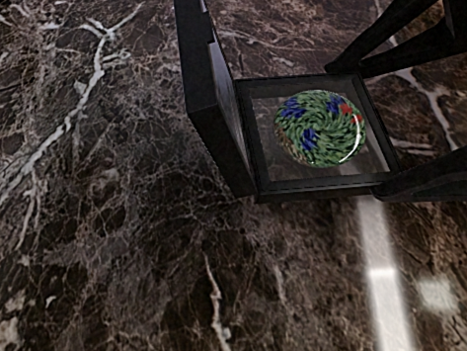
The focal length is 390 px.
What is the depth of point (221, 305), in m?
0.185
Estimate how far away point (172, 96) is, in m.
0.263
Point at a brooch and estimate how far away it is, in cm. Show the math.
Position in the image: (333, 133)
Endpoints: (290, 96), (351, 158)
Span in pixels = √((351 − 290)² + (158 − 96)²) = 87 px
Actual span ≈ 4.3 cm
Distance = focal length × actual span ÷ span in pixels = 390 × 4.3 ÷ 87 = 19.3 cm
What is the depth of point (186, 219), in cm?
21.1
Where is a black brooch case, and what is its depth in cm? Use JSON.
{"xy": [219, 124], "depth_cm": 12.4}
